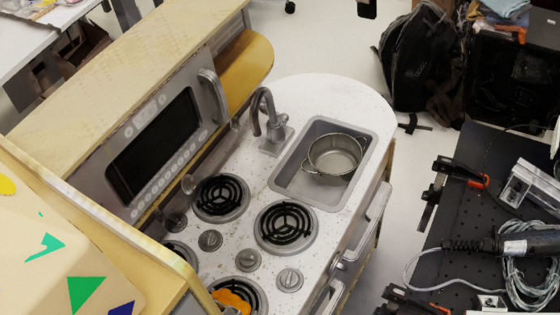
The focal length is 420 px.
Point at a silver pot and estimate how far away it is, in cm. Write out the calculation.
Pixel: (340, 157)
Edges: (320, 182), (345, 133)
Apparent span = sqrt((345 - 320)**2 + (182 - 133)**2) = 55 px
True span ~ 13.6 cm
Distance from the camera = focal length * true span / apparent span = 420 * 13.6 / 55 = 103.9 cm
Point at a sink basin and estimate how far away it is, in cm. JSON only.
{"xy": [290, 186], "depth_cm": 99.8}
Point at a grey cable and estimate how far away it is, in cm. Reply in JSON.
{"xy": [557, 269], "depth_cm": 49.2}
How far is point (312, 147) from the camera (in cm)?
100.5
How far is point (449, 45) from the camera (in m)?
1.577
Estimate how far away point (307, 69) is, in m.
2.106
